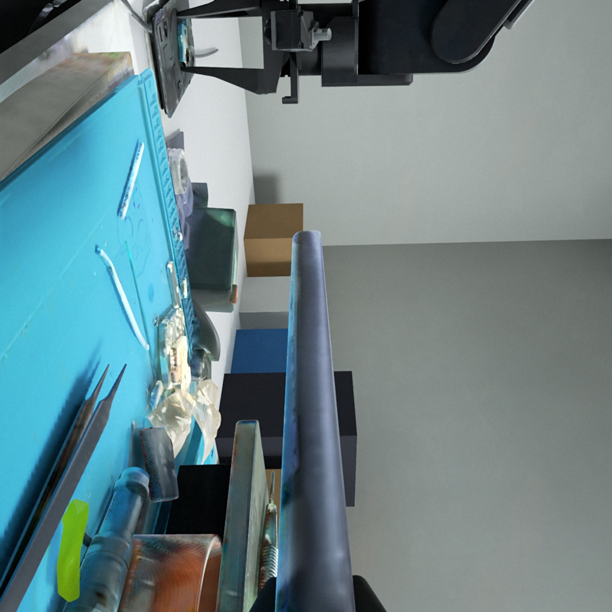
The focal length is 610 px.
(1) How much distance separates the camera from the dark metal tweezers at [39, 519]? In millimeters, please.
Solution: ~190 mm
(2) What is the depth value of the spot at [589, 207]? In millimeters, please.
Solution: ~1265 mm
(3) In this photo, does the crumpled bag at [203, 398] lie less than 200 mm from the point the shot was taken from? (Y/N)
Solution: N
(4) depth from camera for the blue-grey cylinder at [103, 560]
In millimeters, please.
Solution: ~224 mm
